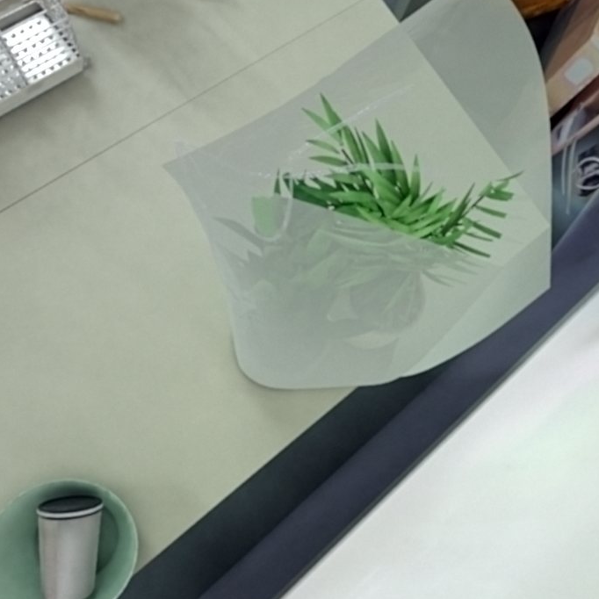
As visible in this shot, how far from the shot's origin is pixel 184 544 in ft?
4.17

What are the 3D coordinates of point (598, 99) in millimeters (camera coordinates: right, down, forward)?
(760, -503, 1329)

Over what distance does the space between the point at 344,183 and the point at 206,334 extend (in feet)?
0.89

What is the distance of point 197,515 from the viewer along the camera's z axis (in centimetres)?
57.3

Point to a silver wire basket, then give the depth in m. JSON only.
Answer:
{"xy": [32, 49], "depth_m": 0.635}

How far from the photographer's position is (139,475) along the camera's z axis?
0.57 metres

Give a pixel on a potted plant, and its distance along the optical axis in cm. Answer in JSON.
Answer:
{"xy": [371, 206], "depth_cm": 43.8}

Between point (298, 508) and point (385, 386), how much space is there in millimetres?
398

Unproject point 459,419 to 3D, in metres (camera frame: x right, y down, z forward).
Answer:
(0.310, 0.233, 0.981)

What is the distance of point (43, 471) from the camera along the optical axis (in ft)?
1.84

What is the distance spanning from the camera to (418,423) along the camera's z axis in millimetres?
1200

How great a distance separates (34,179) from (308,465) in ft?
3.22

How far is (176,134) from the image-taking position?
66.3 cm

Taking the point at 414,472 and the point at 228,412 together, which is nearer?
the point at 228,412

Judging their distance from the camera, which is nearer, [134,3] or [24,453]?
[24,453]

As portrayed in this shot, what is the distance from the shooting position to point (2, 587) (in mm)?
493

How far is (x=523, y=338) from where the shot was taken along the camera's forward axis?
1.19 meters

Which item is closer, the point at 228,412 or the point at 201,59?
the point at 228,412

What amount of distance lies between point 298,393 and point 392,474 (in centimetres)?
50.9
